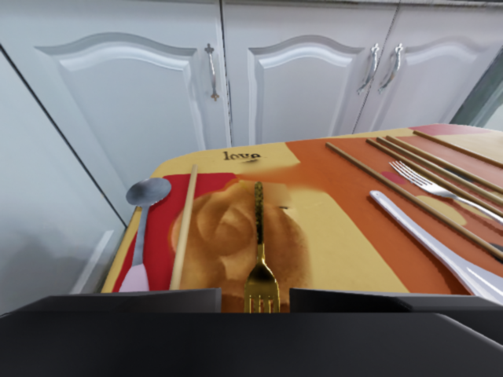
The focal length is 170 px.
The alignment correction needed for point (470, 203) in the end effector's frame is 197 millimeters right and 57 millimeters up.
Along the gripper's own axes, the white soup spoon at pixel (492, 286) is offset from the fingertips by 143 millimeters right, 4 millimeters up and 8 millimeters forward.
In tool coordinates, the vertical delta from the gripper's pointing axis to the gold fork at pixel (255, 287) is 2 millimeters up.
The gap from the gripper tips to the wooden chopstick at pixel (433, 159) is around 295 millimeters.
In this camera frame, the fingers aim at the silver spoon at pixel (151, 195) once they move up.
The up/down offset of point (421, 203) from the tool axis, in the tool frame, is 56 millimeters up.
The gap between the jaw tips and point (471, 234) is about 174 millimeters.
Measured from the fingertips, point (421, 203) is 177 millimeters away.
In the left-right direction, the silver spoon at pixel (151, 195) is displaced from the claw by 106 millimeters left.
